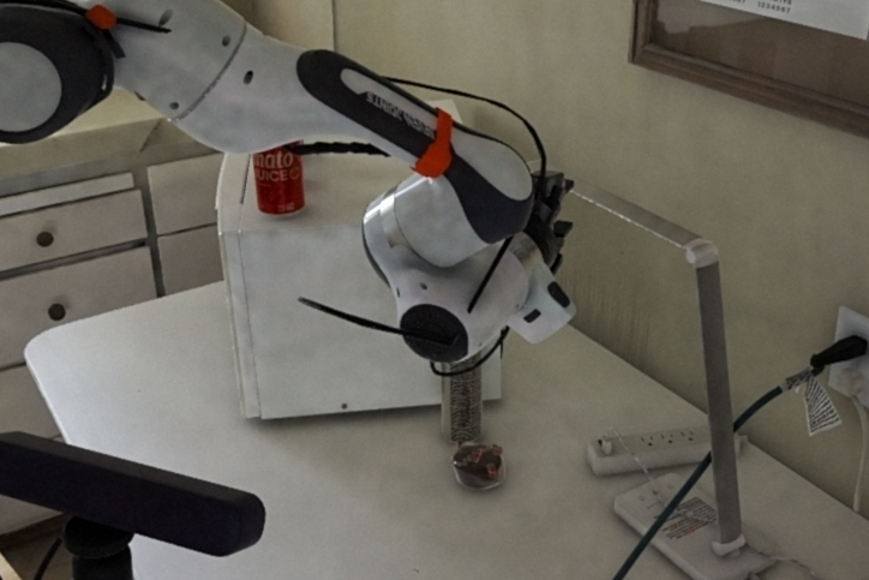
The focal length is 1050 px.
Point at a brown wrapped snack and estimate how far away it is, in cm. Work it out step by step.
Location: (472, 459)
Endpoints: (454, 465), (505, 465)
Apparent size = 505 - 454 = 51 px
Real size ≈ 6.7 cm
Depth = focal length × real size / apparent size = 1050 × 6.7 / 51 = 137.9 cm
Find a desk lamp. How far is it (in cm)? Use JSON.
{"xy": [713, 560], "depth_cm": 121.8}
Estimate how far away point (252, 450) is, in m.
1.458
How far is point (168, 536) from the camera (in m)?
0.542
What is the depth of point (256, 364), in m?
1.464
